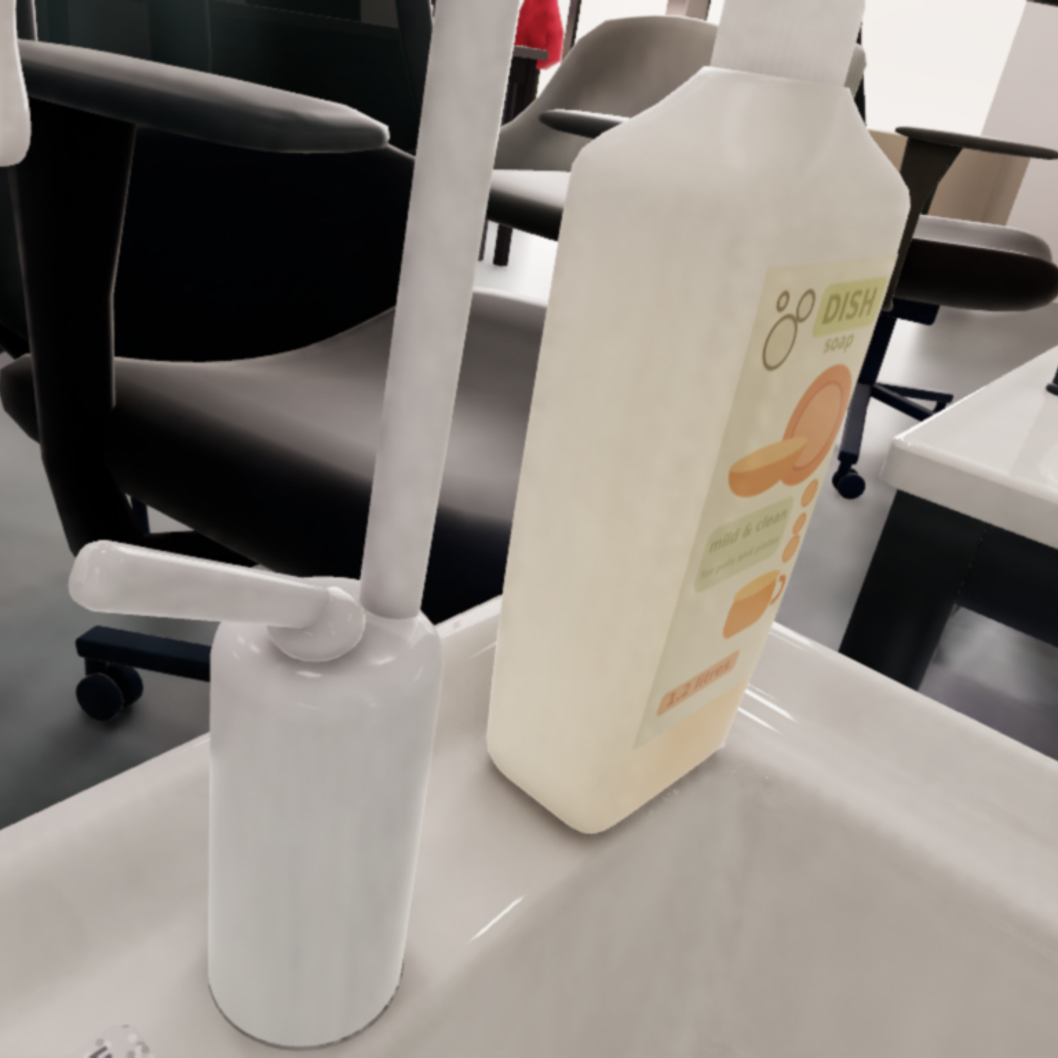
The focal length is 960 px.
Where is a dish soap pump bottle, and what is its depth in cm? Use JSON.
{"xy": [754, 302], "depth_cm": 24.4}
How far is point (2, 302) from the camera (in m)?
0.647
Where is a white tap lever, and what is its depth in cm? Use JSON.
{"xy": [331, 626], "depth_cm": 20.4}
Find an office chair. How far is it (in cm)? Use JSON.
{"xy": [953, 273], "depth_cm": 176.9}
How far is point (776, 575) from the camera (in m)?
0.332
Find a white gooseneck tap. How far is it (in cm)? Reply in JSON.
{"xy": [336, 936], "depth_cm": 23.4}
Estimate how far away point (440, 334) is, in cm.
19.6
